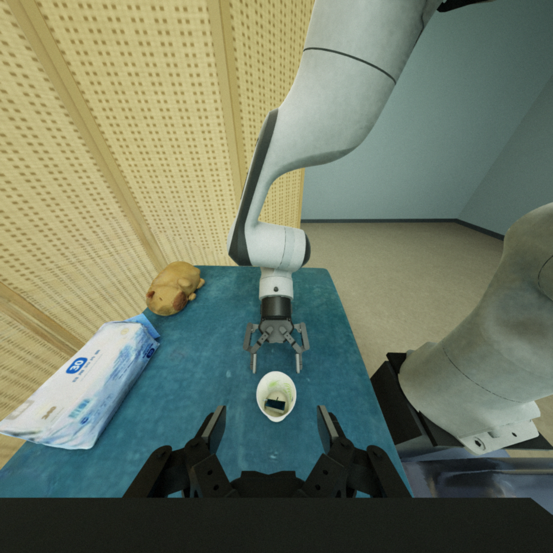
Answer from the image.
1. What left-right and up-down translation of the end effector aligns it with the point at <391, 442>, leaving depth alone, in centimetres?
right 21.9; down 15.7
2. What left-right and up-down translation of the end effector aligns it with the point at <387, 439>, leaving depth alone, in centimetres?
right 21.5; down 15.4
3. Operator question: is the point at <246, 391> on the right of the gripper? True or false?
false
